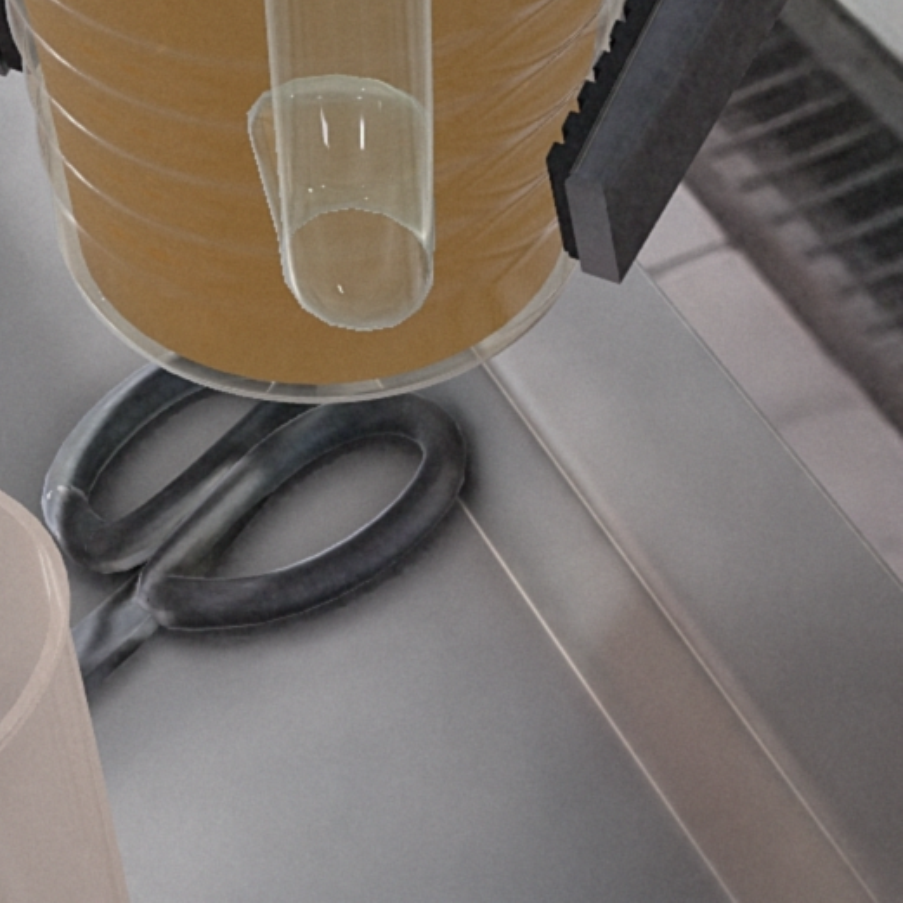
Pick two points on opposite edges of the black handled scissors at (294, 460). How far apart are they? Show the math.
Real size ≈ 8.2 cm
Edge pixels: (62, 550), (439, 405)
Size in the image = √((439 − 62)² + (550 − 405)²) = 404 px
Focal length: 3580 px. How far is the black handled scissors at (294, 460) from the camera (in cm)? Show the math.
Distance = focal length × real size / size in the image = 3580 × 8.2 / 404 = 72.7 cm
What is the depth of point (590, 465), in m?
0.700
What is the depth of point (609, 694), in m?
0.669
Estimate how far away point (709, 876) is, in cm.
63.3
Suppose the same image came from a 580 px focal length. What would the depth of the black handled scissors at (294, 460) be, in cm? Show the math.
Distance = focal length × real size / size in the image = 580 × 8.2 / 404 = 11.8 cm
